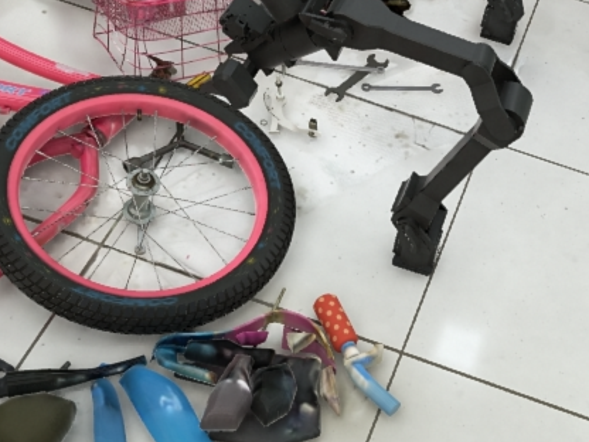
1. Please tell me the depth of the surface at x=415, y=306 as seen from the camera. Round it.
1.7 m, roughly.
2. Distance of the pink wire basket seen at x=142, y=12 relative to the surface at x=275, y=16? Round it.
About 0.7 m apart.
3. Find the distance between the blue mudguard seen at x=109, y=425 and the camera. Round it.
The depth is 1.5 m.
